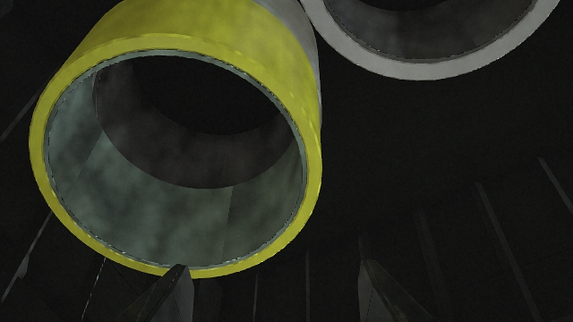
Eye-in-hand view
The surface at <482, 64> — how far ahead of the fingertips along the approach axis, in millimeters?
91
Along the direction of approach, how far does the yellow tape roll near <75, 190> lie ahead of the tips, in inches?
1.9
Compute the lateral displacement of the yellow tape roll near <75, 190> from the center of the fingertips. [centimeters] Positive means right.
-6.5
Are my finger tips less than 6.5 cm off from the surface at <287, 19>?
no
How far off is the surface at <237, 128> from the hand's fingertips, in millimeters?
155
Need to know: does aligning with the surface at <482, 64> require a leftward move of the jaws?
no
